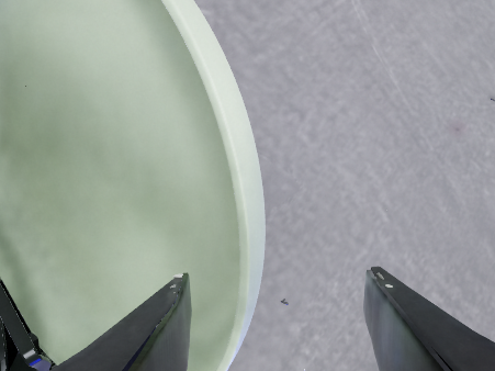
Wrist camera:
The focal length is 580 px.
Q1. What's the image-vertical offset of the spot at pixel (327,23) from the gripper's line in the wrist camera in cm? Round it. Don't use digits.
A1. up three centimetres

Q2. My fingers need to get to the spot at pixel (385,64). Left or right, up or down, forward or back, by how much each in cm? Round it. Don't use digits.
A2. right eight centimetres, then up one centimetre, then forward twenty-six centimetres

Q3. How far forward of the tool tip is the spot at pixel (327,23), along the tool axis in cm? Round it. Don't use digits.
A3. twenty-seven centimetres

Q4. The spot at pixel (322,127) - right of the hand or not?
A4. yep

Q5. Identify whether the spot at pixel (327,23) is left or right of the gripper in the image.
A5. right

